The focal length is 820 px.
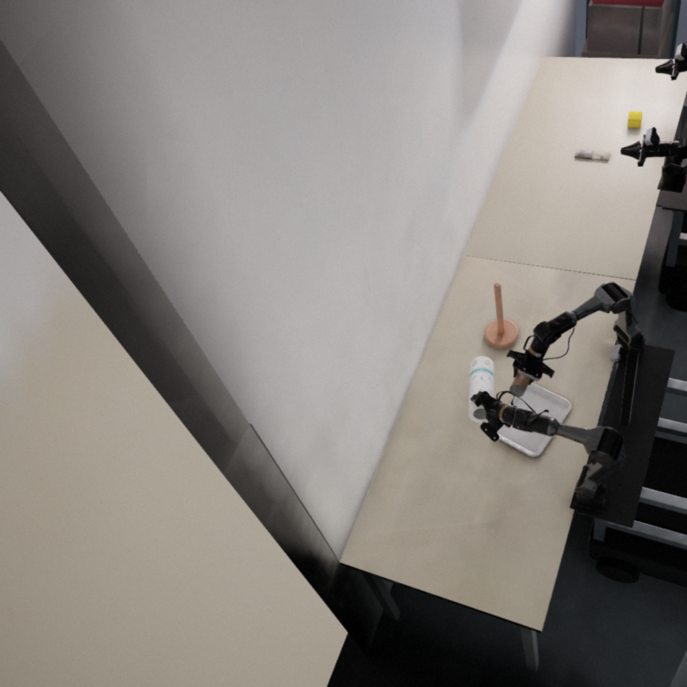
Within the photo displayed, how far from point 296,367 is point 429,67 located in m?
1.144

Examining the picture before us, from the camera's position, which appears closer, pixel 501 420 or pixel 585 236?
pixel 501 420

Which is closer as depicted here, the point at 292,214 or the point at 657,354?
the point at 292,214

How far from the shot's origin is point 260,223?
74.51 inches

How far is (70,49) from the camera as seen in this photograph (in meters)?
1.261

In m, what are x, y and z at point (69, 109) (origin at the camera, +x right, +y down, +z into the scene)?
(-0.428, -0.365, 1.283)

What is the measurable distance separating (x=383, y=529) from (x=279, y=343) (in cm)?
105.2

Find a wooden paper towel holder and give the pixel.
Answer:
(494, 332)

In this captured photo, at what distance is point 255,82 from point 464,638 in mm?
2457

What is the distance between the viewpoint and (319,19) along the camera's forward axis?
194.8 centimetres

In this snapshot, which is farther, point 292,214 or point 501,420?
point 501,420

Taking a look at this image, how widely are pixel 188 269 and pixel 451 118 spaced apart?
5.389 feet

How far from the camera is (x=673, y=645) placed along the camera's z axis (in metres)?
3.153

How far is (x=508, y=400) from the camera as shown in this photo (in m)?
3.047

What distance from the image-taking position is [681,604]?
10.586 feet

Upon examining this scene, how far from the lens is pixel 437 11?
2642 millimetres

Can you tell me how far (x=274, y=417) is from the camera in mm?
2163

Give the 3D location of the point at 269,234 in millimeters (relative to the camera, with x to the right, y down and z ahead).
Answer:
(-175, -257, 1940)
